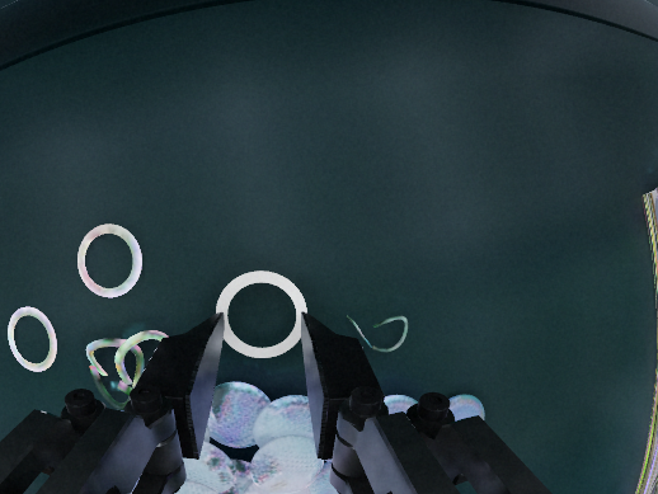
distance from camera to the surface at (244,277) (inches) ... 5
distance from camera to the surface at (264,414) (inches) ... 5
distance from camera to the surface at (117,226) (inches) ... 5
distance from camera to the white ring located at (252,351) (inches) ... 5
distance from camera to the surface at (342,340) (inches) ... 4
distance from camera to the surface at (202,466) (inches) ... 5
